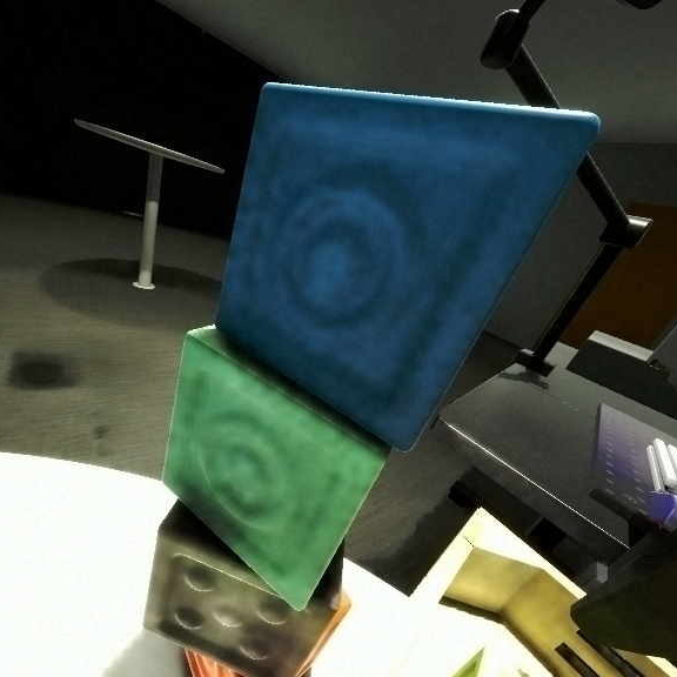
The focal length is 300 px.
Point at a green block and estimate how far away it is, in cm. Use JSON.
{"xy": [234, 421], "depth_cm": 7.1}
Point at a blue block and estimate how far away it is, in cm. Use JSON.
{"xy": [329, 200], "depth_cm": 5.4}
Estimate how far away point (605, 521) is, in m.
0.279
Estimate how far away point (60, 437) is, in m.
1.014
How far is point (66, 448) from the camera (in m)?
0.986
